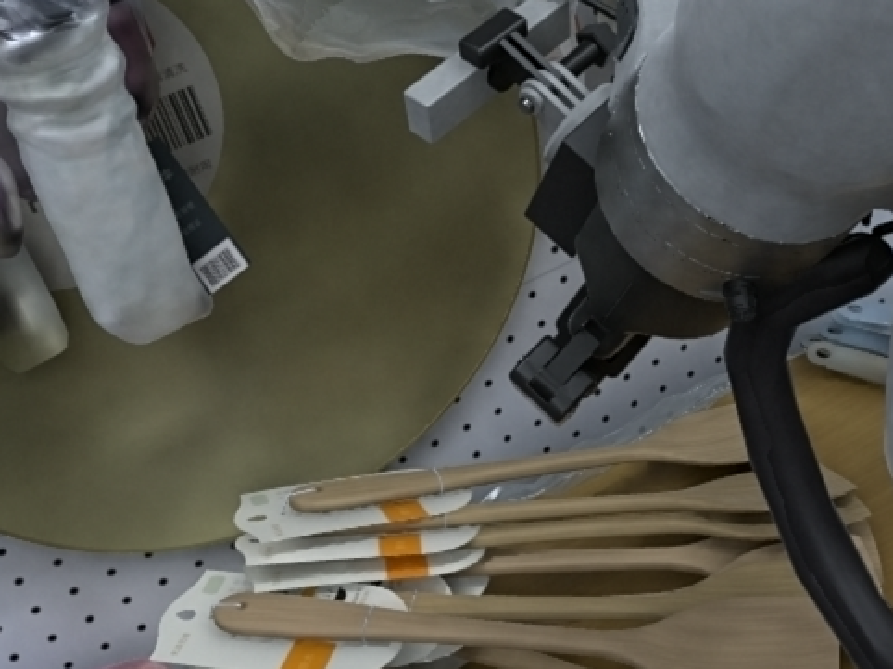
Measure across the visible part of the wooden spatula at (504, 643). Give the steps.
Physical size ~ 38.4 cm
Edge pixels: (159, 628), (838, 658)
Apparent size = sqrt((838 - 159)**2 + (658 - 628)**2) = 680 px
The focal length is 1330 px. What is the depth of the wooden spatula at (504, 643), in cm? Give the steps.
Distance from the camera = focal length * physical size / apparent size = 1330 * 38.4 / 680 = 75.1 cm
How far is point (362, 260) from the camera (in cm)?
83.8
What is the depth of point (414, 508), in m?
0.820
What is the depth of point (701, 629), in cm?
72.9
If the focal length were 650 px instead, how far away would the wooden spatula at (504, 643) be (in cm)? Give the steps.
Distance from the camera = focal length * physical size / apparent size = 650 * 38.4 / 680 = 36.7 cm
